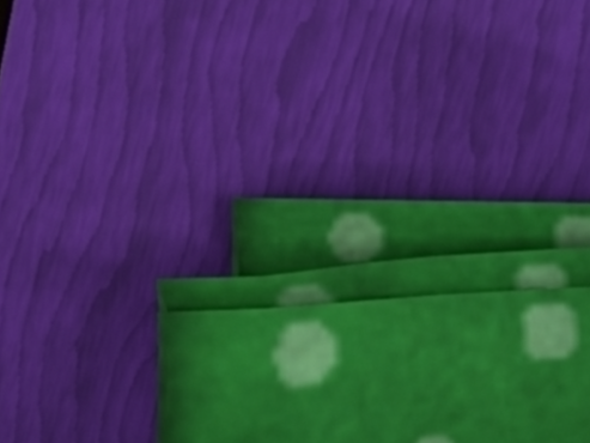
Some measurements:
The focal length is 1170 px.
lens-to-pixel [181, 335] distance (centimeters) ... 15.9
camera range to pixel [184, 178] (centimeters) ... 19.5
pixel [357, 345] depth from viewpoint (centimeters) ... 16.3
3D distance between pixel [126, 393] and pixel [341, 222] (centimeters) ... 4.9
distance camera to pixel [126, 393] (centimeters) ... 20.2
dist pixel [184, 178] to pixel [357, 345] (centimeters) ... 4.8
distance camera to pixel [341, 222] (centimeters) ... 18.8
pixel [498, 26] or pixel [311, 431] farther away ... pixel [498, 26]
